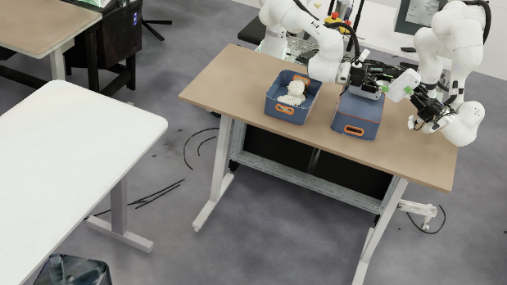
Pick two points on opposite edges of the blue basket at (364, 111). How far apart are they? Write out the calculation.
Physical size ≈ 19.7 cm
Edges: (335, 105), (381, 118)
Size in the image = √((381 - 335)² + (118 - 105)²) = 48 px
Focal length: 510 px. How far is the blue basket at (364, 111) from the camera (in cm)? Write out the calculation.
Depth = focal length · physical size / size in the image = 510 · 19.7 / 48 = 209.3 cm
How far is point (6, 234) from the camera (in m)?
1.662
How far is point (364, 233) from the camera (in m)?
3.031
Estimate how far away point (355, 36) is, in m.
2.075
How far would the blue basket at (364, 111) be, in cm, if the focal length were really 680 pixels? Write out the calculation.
Depth = focal length · physical size / size in the image = 680 · 19.7 / 48 = 279.1 cm
